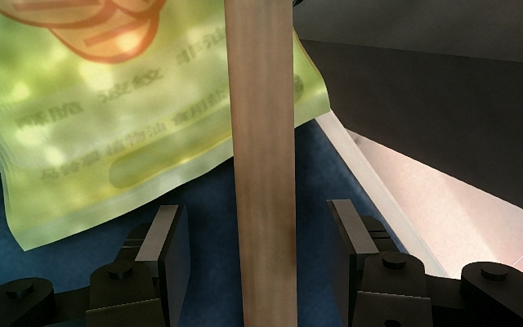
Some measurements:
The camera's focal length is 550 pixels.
Is it a move to the right to line the TCP up with the spot at (x=297, y=284)?
[a] No [b] Yes
Answer: [b] Yes
How far does the TCP still need to travel forward to reach the level of the spot at (x=218, y=190)?
[a] 1.2 inches [b] 0.6 inches
Answer: [b] 0.6 inches
End effector frame, image vertical: up or down toward the spot at (x=297, y=284)?
[a] down [b] up
Answer: [a] down
does the spot at (x=341, y=56) fall within 38 inches of gripper tips
[a] No [b] Yes
Answer: [b] Yes
How far forward along the tool axis does the spot at (x=297, y=284) sit relative to the gripper's fingertips?
[a] 1.6 inches [b] 0.8 inches
Answer: [b] 0.8 inches
in gripper frame, up/down to the spot at (x=218, y=190)? In inches, please.
Answer: up: 0.4 inches
Estimate the left/right move needed to align the gripper with the spot at (x=218, y=190). In inches, please.
Answer: left: 0.4 inches
